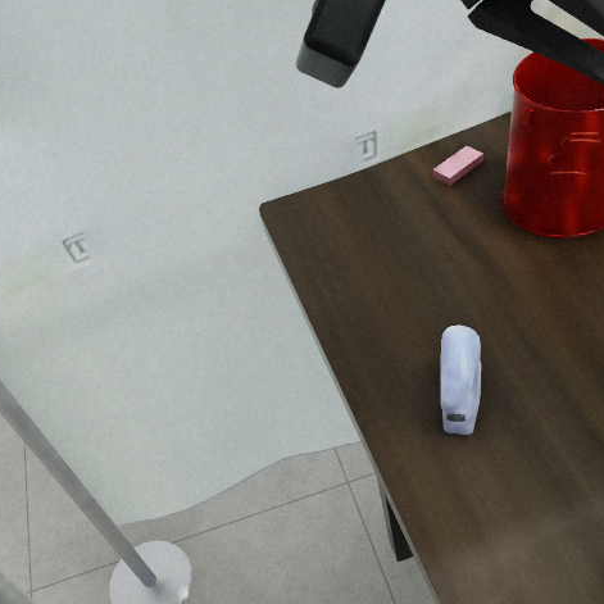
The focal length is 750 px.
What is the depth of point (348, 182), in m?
0.721
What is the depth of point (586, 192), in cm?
58.1
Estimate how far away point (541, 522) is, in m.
0.470
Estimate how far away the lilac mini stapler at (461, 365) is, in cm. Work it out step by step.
True size ~ 7.5 cm
Endpoints: (461, 326), (461, 433)
Apparent size = 433 - 326 = 107 px
Depth = focal length * true size / apparent size = 750 * 7.5 / 107 = 52.6 cm
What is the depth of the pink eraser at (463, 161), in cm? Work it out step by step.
True size ~ 4.6 cm
Endpoints: (438, 179), (478, 151)
Apparent size = sqrt((478 - 438)**2 + (179 - 151)**2) = 49 px
Depth = focal length * true size / apparent size = 750 * 4.6 / 49 = 70.4 cm
